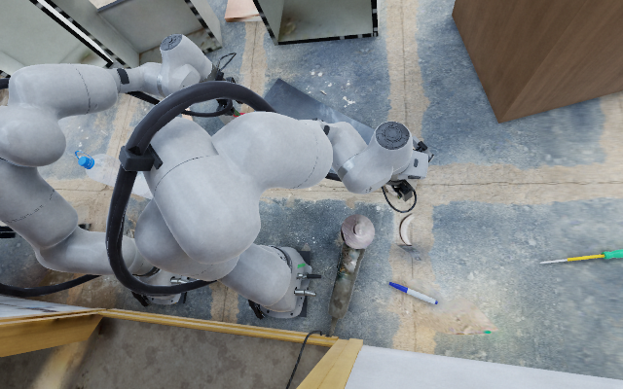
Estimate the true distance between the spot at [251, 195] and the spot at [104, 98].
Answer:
56.0 centimeters
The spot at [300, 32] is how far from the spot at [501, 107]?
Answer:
80.6 centimeters
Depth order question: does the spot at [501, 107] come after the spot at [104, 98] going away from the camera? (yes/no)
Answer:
yes
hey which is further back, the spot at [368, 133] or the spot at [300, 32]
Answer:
the spot at [300, 32]
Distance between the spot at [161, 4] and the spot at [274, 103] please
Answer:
65.1 centimeters
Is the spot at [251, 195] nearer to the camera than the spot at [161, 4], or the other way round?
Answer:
the spot at [251, 195]
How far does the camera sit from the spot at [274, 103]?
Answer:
117.3 centimeters
